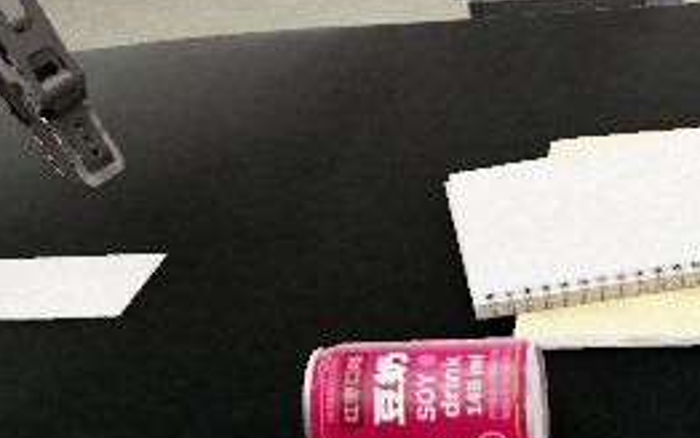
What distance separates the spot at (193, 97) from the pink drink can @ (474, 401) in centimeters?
53.0
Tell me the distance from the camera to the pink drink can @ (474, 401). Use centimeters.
45.8
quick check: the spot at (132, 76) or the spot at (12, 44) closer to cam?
spot at (12, 44)
